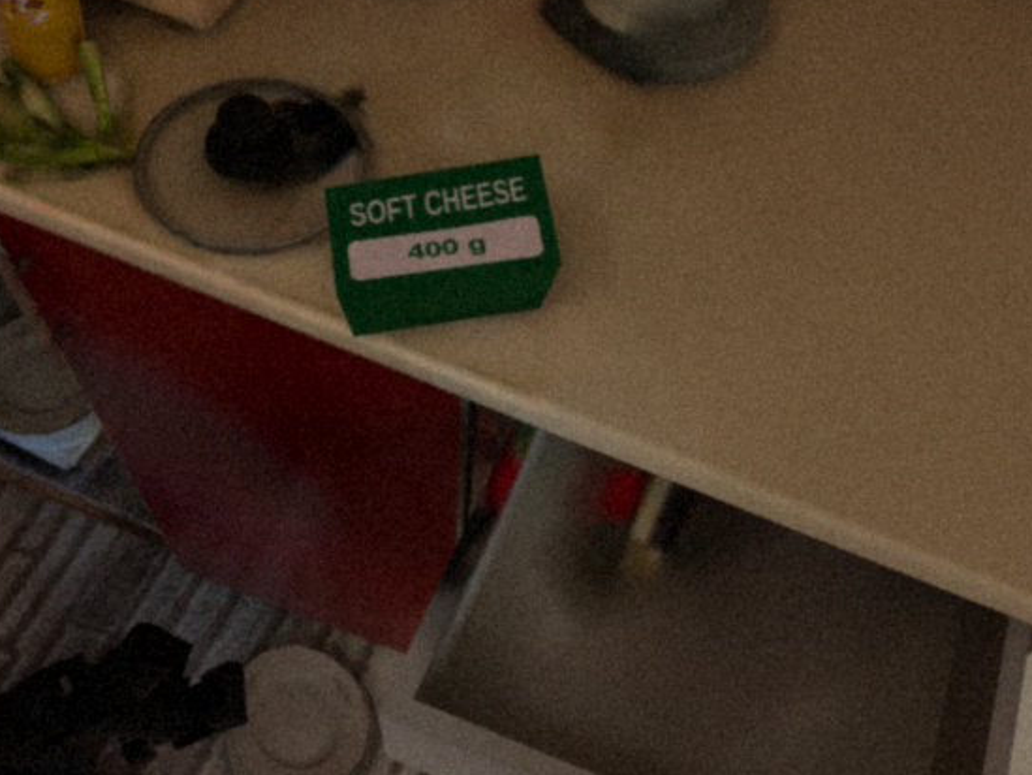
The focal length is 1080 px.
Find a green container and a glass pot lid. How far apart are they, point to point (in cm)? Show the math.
Green container: at (491, 236), depth ≈ 69.3 cm
Glass pot lid: at (194, 158), depth ≈ 75.2 cm
Offset in the image plane ≈ 22.0 cm
Depth offset = 75.2 − 69.3 = 5.9 cm
Straight-line distance = √(offset in the image plane² + depth offset²) = √(22.0² + 5.9²) = 22.8 cm
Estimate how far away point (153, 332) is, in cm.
86.5
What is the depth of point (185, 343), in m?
0.863
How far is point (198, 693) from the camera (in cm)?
118.3
